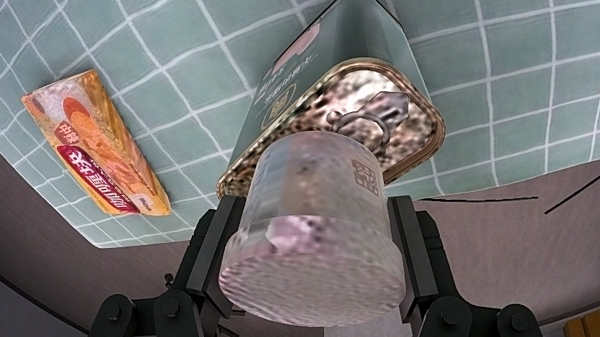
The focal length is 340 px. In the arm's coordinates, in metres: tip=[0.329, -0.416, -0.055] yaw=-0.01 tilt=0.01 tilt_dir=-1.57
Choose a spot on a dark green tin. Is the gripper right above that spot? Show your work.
Dark green tin: at (381, 46)
Where the gripper would land: (319, 178)
Gap right in the picture ≈ 0.023 m
Gap up in the picture ≈ 0.044 m
Picture right, in the arm's axes = (cos(yaw), sin(yaw)) = (cos(-0.01), sin(-0.01)) = (1.000, -0.010)
Picture up, in the arm's axes = (-sin(yaw), cos(yaw)) = (0.010, 1.000)
Move = gap right · picture right + gap up · picture up = 0.023 · (1.000, -0.010) + 0.044 · (0.010, 1.000) = (0.023, 0.044) m
Goal = tip + move = (0.329, -0.416) + (0.023, 0.044) = (0.352, -0.372) m
Distance to move = √(0.023² + 0.044²) = 0.050 m
Lined up (within 0.02 m)? 0.050 ≥ 0.02, so no
